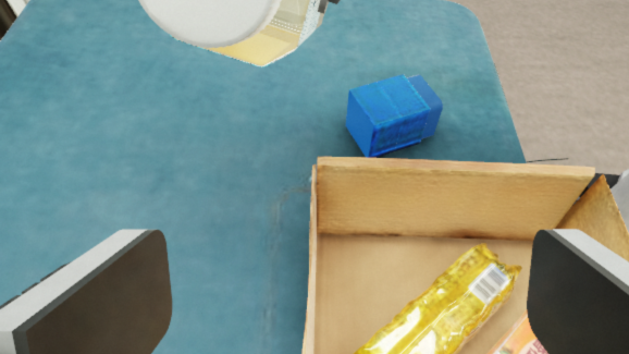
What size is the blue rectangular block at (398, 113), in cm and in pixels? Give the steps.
Physical span: about 11.9 cm
Edge pixels: (347, 128), (441, 101)
Span in the image = sqrt((441 - 347)^2 + (128 - 101)^2) = 98 px
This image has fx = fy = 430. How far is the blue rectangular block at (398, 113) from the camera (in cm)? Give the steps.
Depth = focal length * physical span / span in the image = 430 * 11.9 / 98 = 52.2 cm
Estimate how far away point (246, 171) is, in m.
0.496
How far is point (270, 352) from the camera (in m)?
0.380
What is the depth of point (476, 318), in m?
0.353
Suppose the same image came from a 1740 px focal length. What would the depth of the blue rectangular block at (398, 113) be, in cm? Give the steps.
Depth = focal length * physical span / span in the image = 1740 * 11.9 / 98 = 211.3 cm
